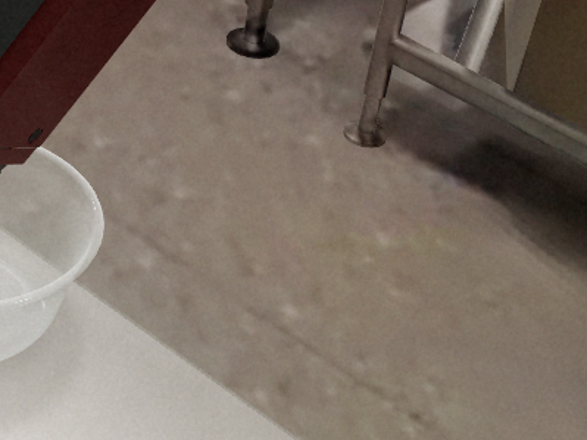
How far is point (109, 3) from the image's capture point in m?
0.380

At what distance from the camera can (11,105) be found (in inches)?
14.88

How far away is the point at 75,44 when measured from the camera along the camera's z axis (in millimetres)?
382

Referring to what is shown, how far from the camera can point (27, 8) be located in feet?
1.201

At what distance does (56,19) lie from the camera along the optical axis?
1.194ft

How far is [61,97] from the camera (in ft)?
1.310

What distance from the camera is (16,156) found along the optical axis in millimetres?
405
